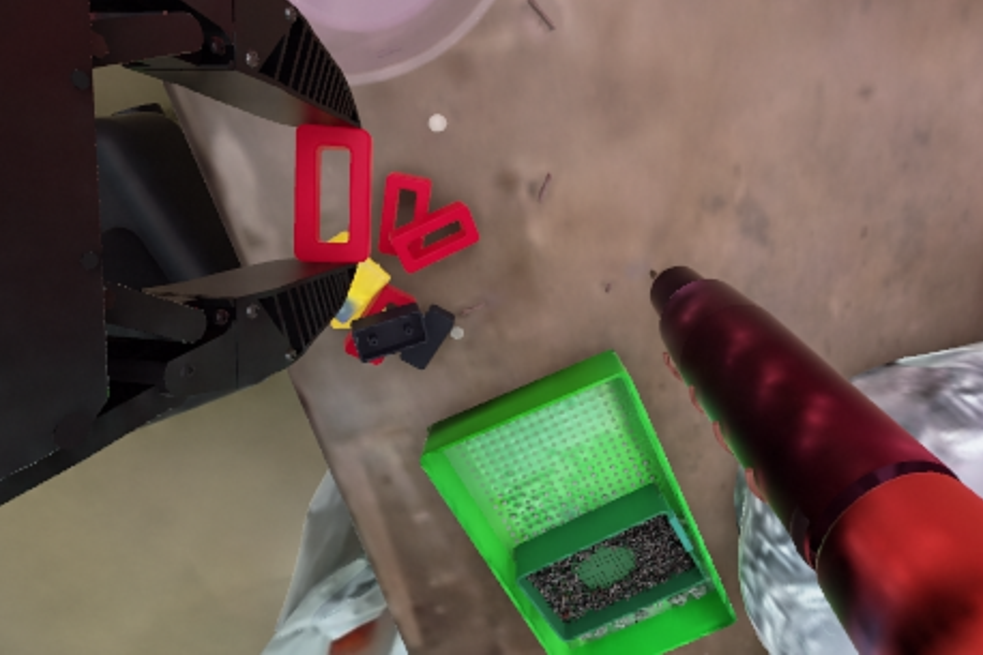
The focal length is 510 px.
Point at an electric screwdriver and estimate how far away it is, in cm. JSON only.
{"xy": [911, 583], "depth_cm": 8.2}
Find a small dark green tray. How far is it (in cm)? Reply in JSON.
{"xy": [582, 533], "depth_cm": 36.0}
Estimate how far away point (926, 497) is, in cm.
9.1
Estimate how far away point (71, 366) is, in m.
0.070
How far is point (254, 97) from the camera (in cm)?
14.0
